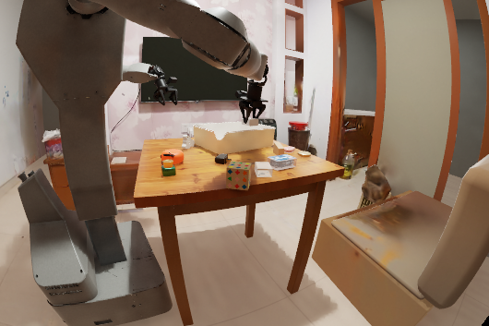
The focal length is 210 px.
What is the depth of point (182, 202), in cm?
48.1
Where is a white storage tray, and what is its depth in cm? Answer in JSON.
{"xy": [237, 137], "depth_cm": 83.5}
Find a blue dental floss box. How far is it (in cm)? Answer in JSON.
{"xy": [279, 159], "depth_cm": 67.1}
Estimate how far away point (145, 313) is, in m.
0.580
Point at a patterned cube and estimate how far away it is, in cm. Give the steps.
Location: (238, 173)
Edge pixels: (237, 189), (239, 161)
Span in the image = sqrt((239 - 237)^2 + (189 - 161)^2) = 28 px
Physical span ≈ 7.1 cm
Distance = focal length * physical span / span in the image = 210 * 7.1 / 28 = 53.2 cm
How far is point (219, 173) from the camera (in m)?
0.621
